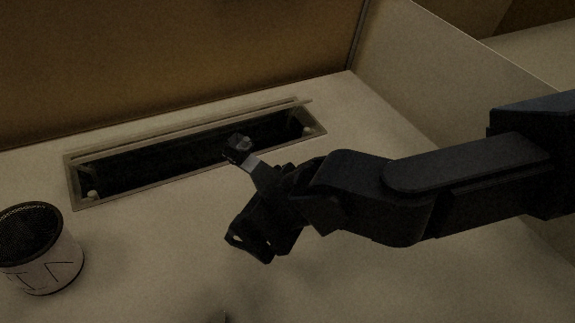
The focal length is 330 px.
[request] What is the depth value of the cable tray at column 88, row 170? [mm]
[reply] The estimated depth of the cable tray at column 88, row 170 from the camera is 560 millimeters.
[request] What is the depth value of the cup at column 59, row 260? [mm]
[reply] The estimated depth of the cup at column 59, row 260 from the camera is 397 millimeters.
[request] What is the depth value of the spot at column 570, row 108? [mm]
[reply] The estimated depth of the spot at column 570, row 108 from the camera is 303 millimeters.
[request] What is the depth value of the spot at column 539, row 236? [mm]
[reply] The estimated depth of the spot at column 539, row 236 from the camera is 597 millimeters.
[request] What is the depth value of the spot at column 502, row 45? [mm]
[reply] The estimated depth of the spot at column 502, row 45 from the camera is 1119 millimeters.
